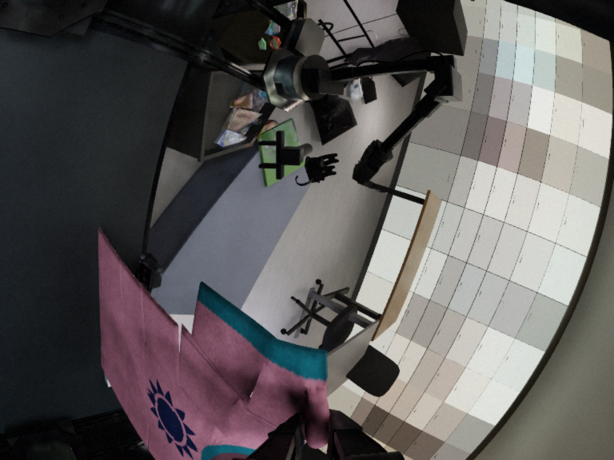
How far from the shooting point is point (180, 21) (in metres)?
0.37

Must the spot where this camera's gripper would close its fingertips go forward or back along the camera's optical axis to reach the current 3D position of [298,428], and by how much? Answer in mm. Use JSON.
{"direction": "back", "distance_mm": 20}

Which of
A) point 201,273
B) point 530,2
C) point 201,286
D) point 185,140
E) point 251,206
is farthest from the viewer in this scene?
point 251,206

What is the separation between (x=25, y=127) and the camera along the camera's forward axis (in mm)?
245

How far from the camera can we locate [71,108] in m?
0.30

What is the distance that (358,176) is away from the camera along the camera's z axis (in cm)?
57.0

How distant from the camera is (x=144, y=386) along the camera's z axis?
304 millimetres

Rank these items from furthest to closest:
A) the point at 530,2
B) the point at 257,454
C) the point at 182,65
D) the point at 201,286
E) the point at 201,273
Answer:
the point at 201,273, the point at 182,65, the point at 530,2, the point at 201,286, the point at 257,454

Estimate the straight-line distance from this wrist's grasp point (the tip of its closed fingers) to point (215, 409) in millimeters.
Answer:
116

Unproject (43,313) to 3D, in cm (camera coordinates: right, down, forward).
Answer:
(-47.3, 15.0, 33.8)

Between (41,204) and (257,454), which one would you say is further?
(41,204)

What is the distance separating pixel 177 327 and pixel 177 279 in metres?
0.97

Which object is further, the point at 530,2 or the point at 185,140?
the point at 185,140

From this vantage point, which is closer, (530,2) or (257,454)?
(257,454)

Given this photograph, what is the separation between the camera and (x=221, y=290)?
131.4cm

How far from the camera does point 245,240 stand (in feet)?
4.39

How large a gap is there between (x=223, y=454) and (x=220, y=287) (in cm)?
113.5

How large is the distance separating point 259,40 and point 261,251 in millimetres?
1007

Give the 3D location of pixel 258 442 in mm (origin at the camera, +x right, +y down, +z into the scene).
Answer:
(-42, 185, 196)

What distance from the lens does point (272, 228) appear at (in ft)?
4.79

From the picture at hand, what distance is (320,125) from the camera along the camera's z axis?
1.82 meters

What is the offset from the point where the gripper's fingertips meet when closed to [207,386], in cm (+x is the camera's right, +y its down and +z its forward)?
(-8.9, 2.3, 6.5)

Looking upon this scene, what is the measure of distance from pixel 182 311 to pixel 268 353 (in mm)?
1180

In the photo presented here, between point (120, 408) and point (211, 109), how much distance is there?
989 mm

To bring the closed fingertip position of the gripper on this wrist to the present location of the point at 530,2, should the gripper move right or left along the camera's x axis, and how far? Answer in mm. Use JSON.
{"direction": "right", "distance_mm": 345}

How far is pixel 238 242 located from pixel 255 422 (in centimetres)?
116.3

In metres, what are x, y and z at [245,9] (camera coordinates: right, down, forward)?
(-0.148, -0.529, 0.524)
